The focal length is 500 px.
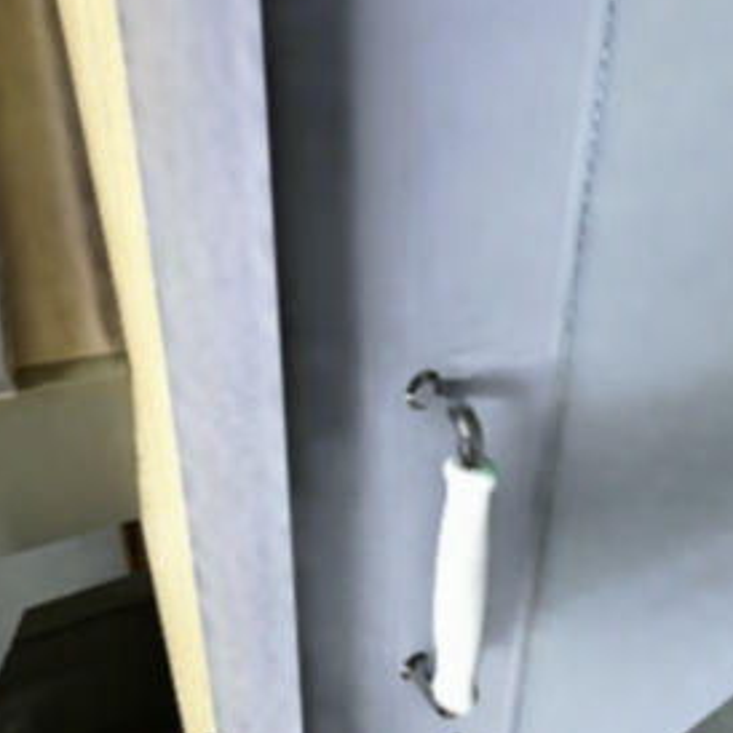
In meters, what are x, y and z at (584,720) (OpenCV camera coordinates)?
(0.125, 0.215, 0.341)

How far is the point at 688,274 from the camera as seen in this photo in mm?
241

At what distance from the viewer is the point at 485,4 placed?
0.140 metres

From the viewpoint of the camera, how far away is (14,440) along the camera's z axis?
232mm

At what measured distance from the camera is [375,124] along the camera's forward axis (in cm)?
13.5

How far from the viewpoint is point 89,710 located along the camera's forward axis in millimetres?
605

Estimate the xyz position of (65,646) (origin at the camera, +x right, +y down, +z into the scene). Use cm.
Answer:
(-50.1, 43.5, 77.0)

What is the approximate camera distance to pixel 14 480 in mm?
288

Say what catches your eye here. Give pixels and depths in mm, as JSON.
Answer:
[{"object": "large black box", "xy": [78, 605], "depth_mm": 914}]

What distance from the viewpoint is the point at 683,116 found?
204 mm

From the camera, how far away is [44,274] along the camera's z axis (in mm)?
211

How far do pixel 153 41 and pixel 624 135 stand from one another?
0.557 feet
